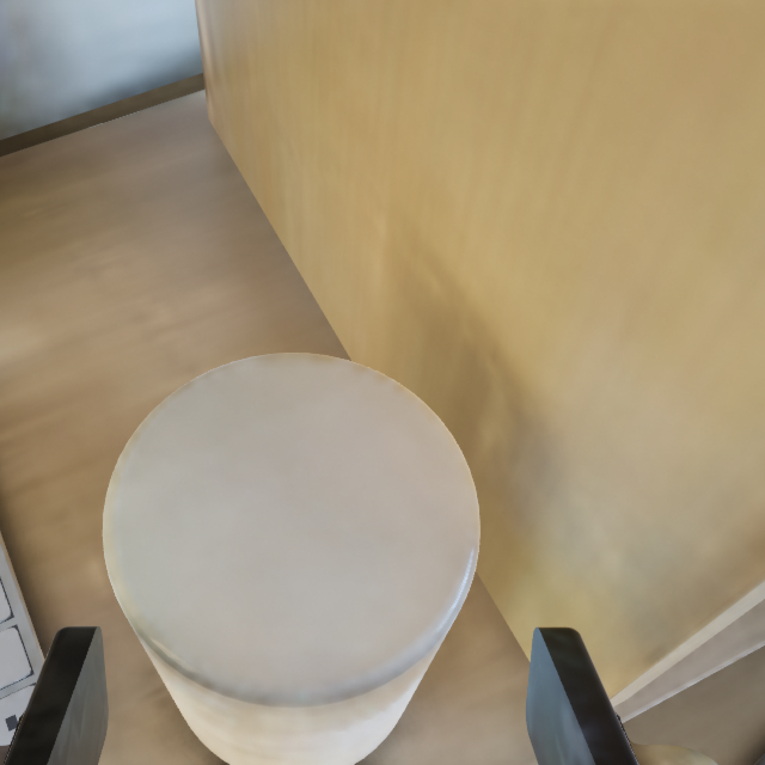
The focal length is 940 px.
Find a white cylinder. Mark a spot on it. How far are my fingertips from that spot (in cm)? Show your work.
Where the fingertips would meet: pixel (318, 643), depth ~ 17.2 cm
White cylinder: pixel (246, 533), depth ~ 15.8 cm
Ahead = object depth - fingertip depth = 15.8 - 17.2 = -1.4 cm
Right of the fingertips ~ -1.2 cm
Down from the fingertips ~ -2.2 cm
Straight-line distance = sqrt(ahead**2 + right**2 + down**2) = sqrt((-1.4)**2 + (-1.2)**2 + (-2.2)**2) = 2.9 cm
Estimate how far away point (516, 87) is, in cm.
14.4
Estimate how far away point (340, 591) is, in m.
0.153
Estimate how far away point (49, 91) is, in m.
0.351
